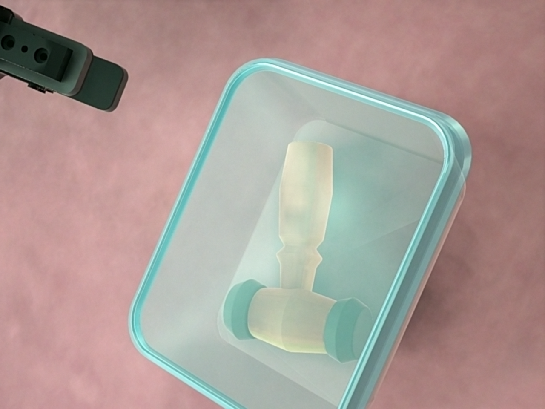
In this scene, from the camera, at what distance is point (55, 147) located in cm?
46.7

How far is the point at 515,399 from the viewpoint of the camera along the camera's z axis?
32.0 cm

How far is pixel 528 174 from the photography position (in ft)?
1.09

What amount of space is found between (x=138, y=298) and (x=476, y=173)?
0.15m

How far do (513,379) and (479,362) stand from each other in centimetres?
1.5

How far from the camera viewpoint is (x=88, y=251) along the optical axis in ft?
1.44

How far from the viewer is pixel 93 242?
0.44m

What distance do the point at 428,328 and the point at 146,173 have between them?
0.567 ft

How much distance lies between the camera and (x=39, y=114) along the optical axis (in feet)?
1.57

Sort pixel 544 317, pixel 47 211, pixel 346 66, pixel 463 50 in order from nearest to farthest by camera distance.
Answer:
pixel 544 317 → pixel 463 50 → pixel 346 66 → pixel 47 211

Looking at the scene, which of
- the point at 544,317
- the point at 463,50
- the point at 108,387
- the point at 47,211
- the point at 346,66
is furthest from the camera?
the point at 47,211

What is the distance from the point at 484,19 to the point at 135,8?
200mm

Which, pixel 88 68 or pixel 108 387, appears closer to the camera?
pixel 88 68

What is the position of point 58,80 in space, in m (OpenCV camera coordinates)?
(-0.087, -0.050, 0.331)

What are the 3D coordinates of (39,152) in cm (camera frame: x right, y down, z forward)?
(-13.5, -3.0, 47.3)

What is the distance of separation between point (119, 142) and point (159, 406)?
0.470 feet

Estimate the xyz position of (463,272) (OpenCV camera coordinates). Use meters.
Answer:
(0.079, 0.028, 0.338)

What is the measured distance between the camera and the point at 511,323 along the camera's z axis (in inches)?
12.78

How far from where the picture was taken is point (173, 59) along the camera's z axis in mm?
437

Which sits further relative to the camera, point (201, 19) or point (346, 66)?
point (201, 19)

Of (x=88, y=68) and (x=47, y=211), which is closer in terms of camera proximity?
(x=88, y=68)

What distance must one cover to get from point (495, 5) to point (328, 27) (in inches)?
3.16

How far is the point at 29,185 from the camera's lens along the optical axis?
470 mm
